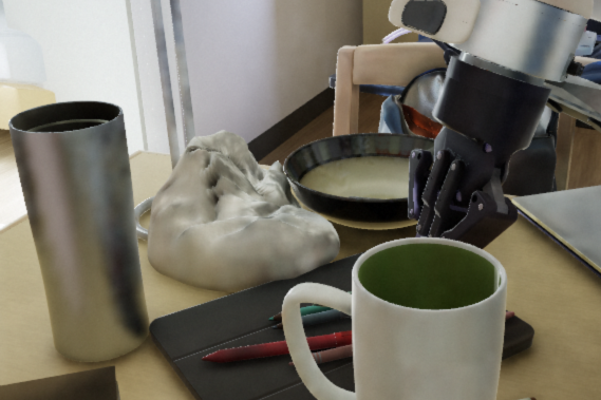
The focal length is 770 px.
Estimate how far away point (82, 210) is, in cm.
54.3
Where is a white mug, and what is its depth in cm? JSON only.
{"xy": [413, 299], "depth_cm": 46.8}
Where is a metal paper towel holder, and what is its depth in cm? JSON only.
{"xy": [188, 109], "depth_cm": 79.5}
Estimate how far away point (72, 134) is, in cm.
52.0
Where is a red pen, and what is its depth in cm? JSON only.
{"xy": [268, 348], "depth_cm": 57.0}
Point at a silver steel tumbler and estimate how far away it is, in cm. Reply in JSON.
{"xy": [90, 304], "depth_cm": 57.3}
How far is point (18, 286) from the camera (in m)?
0.70
